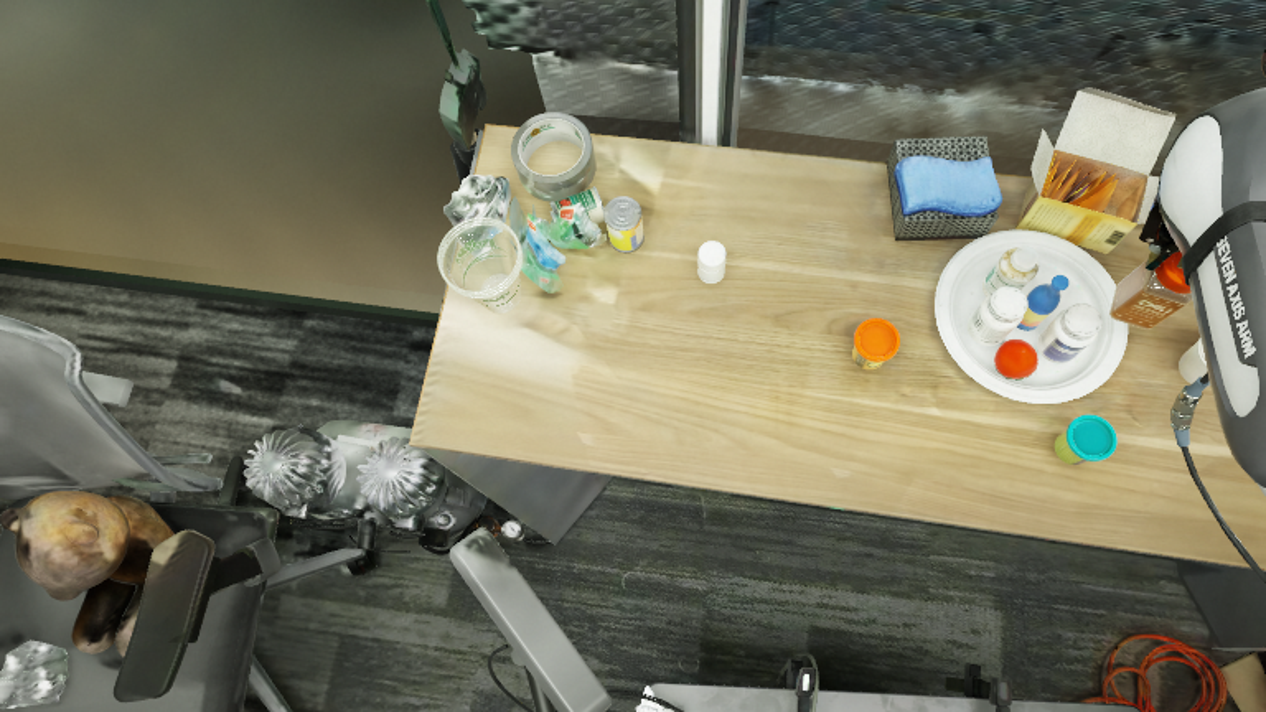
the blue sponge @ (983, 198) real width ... 2.5 inches
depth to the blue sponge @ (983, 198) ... 39.3 inches
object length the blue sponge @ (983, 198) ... 4.5 inches
